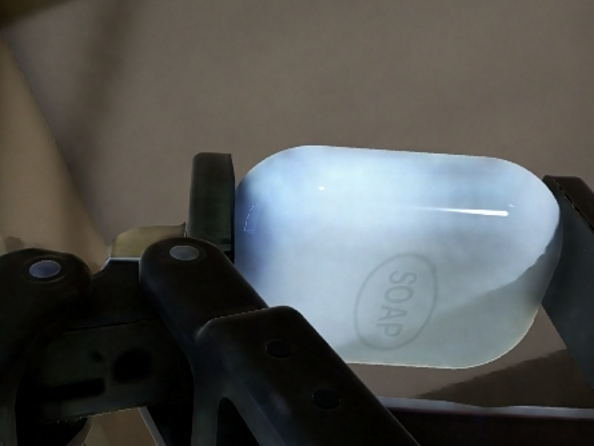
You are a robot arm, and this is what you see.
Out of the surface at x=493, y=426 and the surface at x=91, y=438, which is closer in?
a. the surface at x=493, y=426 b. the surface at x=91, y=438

a

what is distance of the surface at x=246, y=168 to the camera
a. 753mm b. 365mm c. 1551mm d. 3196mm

b

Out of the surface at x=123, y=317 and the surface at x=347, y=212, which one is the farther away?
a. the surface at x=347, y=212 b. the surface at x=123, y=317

a

